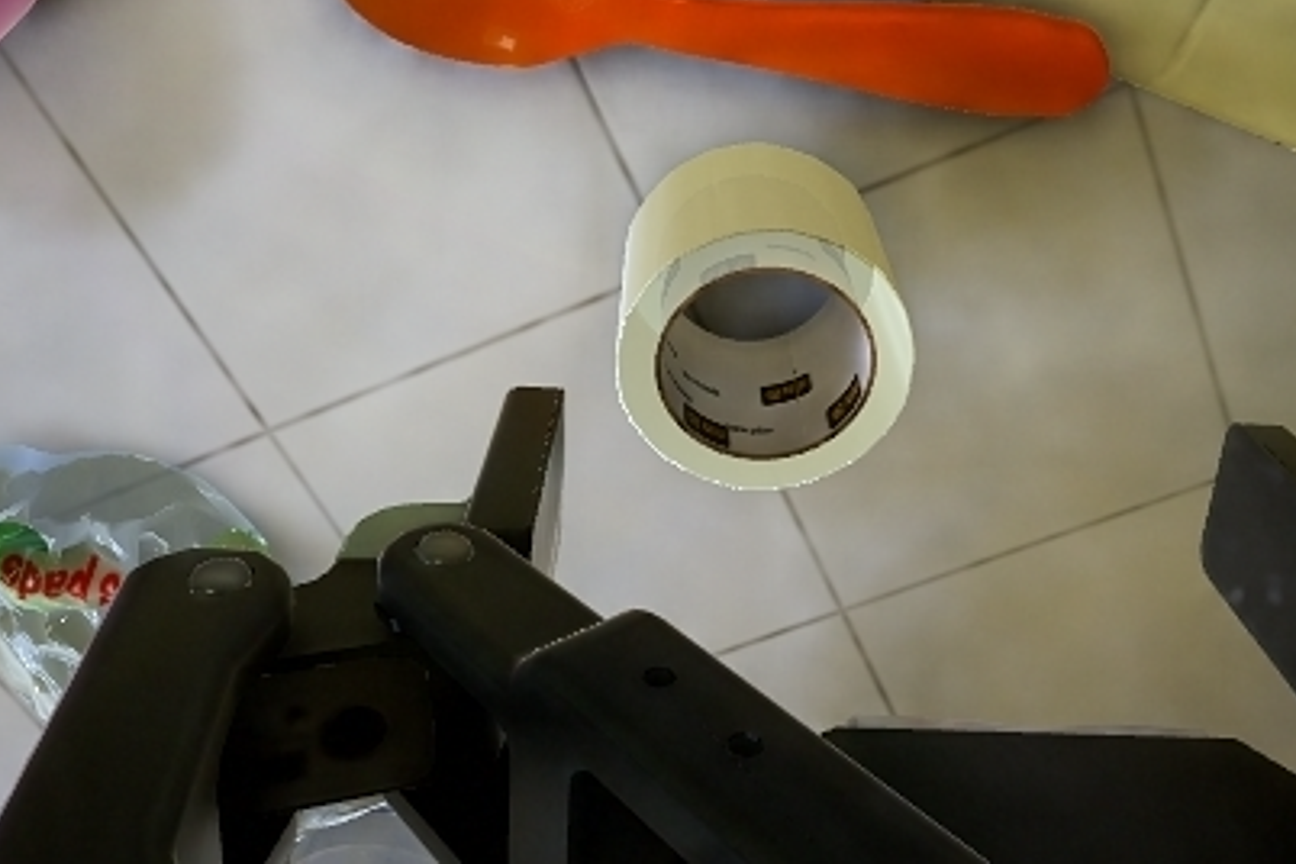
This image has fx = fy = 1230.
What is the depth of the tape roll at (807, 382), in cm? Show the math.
Actual span ≈ 7.2 cm
Opposite edges: (765, 145), (765, 489)
Apparent span = 489 - 145 = 344 px
Depth = focal length × actual span / apparent span = 1230 × 7.2 / 344 = 25.7 cm
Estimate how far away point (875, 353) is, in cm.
23.7
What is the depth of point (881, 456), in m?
0.305
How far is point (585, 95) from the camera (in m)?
0.263
